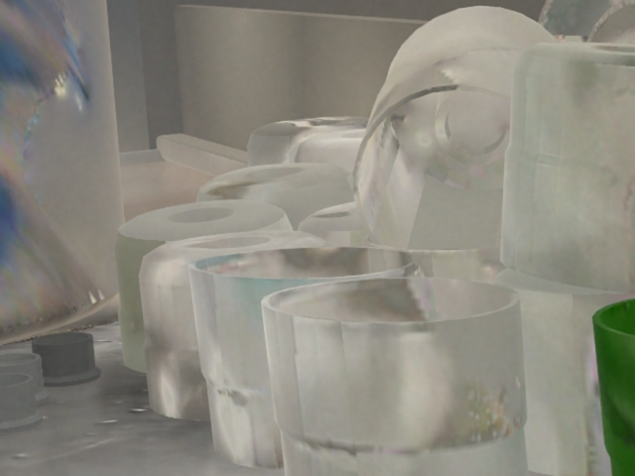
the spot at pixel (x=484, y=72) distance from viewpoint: 56.2 cm
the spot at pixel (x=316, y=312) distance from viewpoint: 51.5 cm
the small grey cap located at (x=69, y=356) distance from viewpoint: 64.6 cm
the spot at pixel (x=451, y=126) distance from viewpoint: 60.4 cm
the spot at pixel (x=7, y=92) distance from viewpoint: 70.7 cm
